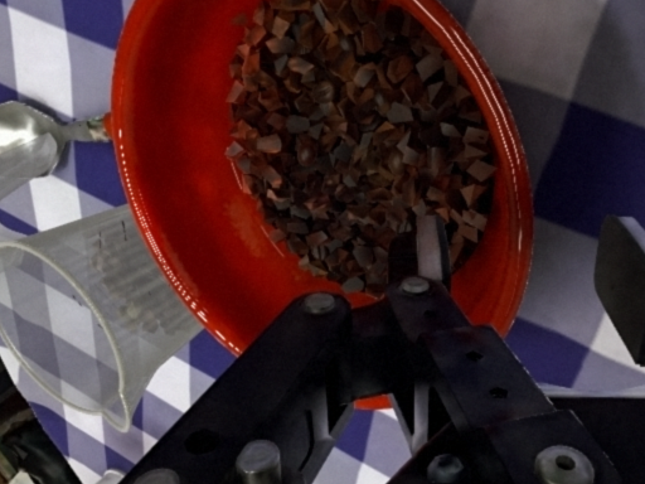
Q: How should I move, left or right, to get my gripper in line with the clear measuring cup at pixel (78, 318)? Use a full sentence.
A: The side of the gripper that the clear measuring cup at pixel (78, 318) is on is the left.
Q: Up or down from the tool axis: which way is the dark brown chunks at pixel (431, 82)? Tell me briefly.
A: Shift up.
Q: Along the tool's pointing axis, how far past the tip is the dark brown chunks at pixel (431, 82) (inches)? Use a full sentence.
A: Ignoring sideways offset, the dark brown chunks at pixel (431, 82) is ahead of the fingertips along the gripper's axis by 2.7 inches.
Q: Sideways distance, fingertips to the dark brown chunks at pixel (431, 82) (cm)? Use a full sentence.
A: For the fingers to line up with the dark brown chunks at pixel (431, 82), the hand should shift 2.1 centimeters left.
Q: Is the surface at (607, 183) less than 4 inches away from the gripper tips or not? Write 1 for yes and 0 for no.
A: 1
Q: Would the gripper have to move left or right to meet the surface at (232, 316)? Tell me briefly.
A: The surface at (232, 316) is positioned to the gripper's left.
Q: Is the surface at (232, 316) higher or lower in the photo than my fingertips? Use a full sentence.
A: The surface at (232, 316) is lower in the photo.
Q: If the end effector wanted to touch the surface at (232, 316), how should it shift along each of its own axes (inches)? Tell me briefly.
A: You'd move 4.0 inches left, 2.6 inches down and 2.8 inches forward.
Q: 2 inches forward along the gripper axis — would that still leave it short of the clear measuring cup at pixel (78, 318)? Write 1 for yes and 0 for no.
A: 1
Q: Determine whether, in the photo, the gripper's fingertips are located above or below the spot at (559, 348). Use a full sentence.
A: In the photo, the gripper's fingertips are above the spot at (559, 348).
